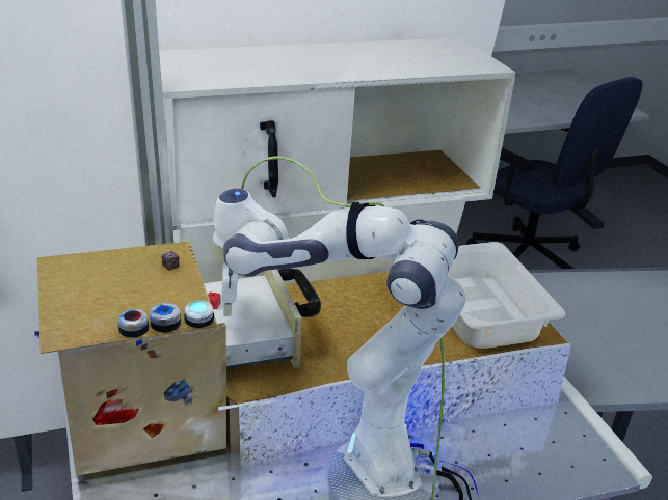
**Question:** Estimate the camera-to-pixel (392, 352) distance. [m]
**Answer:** Looks like 1.86 m.

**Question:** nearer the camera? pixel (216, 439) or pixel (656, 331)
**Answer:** Pixel (216, 439).

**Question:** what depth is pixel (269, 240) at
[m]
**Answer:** Its depth is about 1.84 m.

